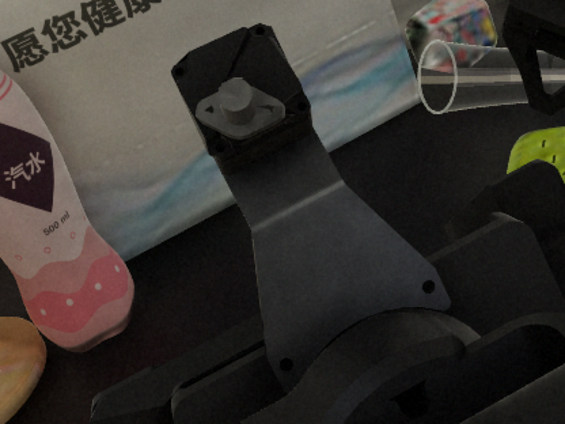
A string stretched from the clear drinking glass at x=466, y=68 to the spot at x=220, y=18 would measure 0.153 m.
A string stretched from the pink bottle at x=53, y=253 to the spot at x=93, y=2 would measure 0.141 m.
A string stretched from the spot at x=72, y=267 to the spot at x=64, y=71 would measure 0.112 m.
